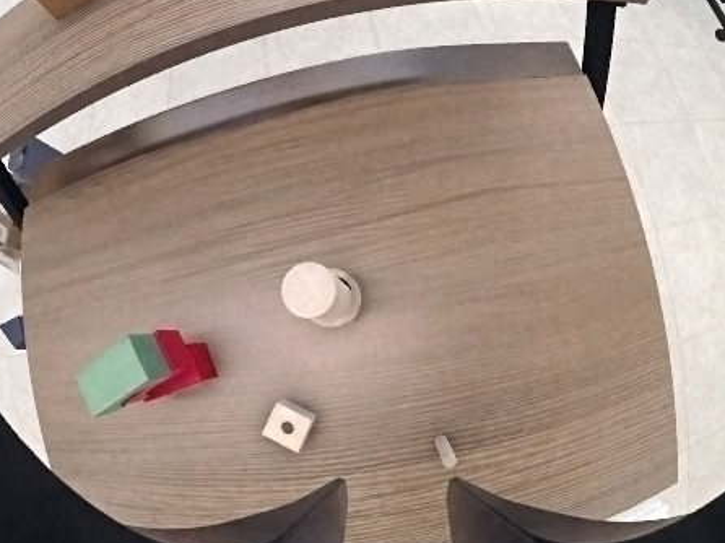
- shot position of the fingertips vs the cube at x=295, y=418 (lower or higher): lower
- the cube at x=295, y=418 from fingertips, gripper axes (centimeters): 7 left, 9 down, 13 forward
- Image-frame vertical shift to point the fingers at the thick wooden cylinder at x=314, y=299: up
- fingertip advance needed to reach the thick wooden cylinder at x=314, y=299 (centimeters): 10
